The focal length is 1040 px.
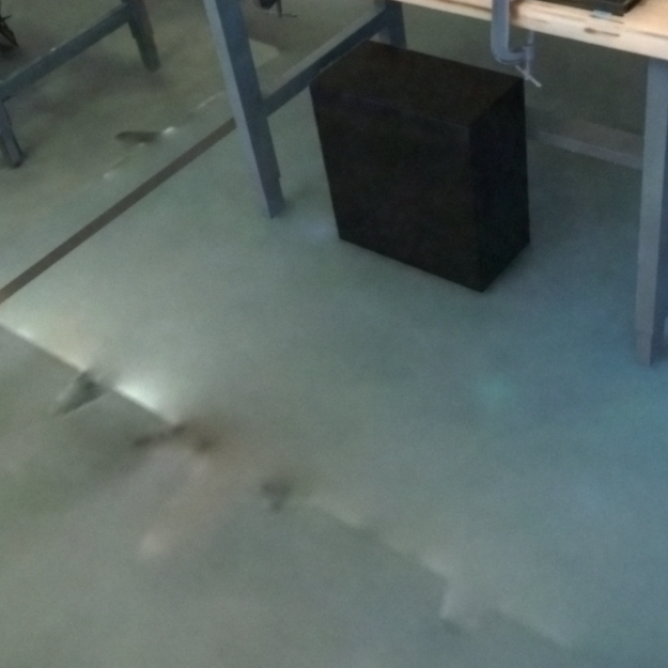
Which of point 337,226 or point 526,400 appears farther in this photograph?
point 337,226

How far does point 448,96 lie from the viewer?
2205mm

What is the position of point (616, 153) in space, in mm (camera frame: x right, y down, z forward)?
(613, -392, 2240)

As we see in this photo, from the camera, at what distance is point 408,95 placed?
2.233m

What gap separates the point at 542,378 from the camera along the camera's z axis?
7.227ft

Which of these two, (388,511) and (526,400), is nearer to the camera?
(388,511)

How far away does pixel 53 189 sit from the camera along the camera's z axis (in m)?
3.040

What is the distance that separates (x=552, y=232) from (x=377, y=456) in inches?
31.24

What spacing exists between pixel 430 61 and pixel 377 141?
21.8cm

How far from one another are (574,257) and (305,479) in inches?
34.22

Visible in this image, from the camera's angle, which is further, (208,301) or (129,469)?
(208,301)

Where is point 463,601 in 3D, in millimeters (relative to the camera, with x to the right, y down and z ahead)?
(231, 477, 1852)

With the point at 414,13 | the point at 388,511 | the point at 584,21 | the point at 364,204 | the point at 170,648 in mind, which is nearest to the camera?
the point at 584,21

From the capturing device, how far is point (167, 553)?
2.033 m

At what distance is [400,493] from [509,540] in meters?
0.239

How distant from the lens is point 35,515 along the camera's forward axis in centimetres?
215.6

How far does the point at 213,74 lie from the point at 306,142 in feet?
1.886

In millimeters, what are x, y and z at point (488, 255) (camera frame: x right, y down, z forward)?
(356, -179, 2375)

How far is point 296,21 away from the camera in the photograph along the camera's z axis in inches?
140.41

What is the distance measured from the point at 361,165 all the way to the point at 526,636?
113.5cm

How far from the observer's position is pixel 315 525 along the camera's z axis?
2024 millimetres

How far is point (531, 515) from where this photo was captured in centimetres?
195.9

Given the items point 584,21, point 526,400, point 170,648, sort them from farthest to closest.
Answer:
1. point 526,400
2. point 170,648
3. point 584,21
